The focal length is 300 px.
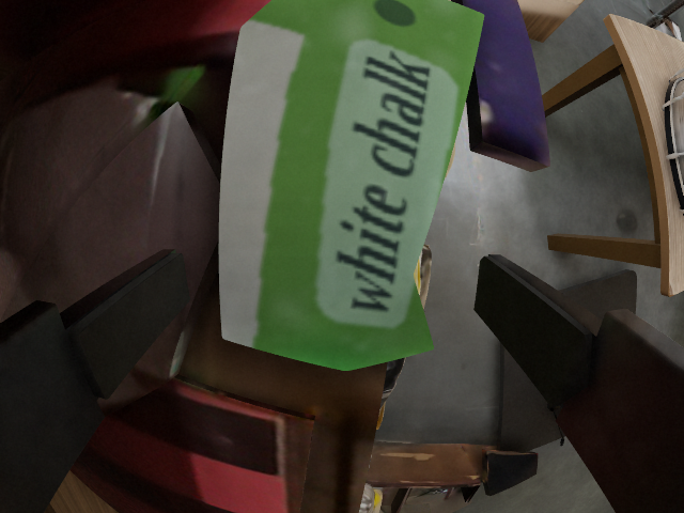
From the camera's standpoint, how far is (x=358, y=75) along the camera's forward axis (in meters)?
0.078

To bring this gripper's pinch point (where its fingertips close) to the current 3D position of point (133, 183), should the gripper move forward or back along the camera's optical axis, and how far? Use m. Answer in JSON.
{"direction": "forward", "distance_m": 0.021}

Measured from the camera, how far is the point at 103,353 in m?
0.039

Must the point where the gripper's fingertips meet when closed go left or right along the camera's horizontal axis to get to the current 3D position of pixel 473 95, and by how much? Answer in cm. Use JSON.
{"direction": "right", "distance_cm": 4.8}

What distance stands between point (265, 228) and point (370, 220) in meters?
0.029

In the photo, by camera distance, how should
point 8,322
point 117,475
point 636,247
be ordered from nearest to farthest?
point 8,322, point 117,475, point 636,247

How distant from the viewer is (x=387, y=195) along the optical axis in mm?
84

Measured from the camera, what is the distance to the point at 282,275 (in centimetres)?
8.5

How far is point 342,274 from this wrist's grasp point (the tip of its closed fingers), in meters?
0.009

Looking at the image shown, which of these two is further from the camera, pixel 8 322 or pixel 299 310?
pixel 299 310

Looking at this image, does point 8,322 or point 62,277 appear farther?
point 62,277

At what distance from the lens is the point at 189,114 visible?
0.099 meters

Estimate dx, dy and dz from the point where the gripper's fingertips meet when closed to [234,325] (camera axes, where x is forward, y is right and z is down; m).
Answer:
(0.007, -0.029, 0.014)

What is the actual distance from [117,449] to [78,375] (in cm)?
16.4

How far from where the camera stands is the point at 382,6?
0.243 ft

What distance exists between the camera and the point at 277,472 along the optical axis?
0.115m

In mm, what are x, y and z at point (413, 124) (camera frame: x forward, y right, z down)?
(81, 21, -38)

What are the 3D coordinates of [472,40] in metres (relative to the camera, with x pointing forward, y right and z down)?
(0.076, 0.043, -0.071)

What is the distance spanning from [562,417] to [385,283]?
5.9cm

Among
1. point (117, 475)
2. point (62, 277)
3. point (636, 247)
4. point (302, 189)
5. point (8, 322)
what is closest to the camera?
point (8, 322)

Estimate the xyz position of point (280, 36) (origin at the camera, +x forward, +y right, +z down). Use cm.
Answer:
(7.6, -1.9, -6.8)

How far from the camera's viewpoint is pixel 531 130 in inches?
3.27

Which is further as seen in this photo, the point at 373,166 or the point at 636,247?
the point at 636,247

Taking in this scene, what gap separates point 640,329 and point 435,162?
6.9 cm

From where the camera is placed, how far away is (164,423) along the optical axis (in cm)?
11.7

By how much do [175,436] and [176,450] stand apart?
0.011m

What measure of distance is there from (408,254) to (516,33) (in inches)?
3.75
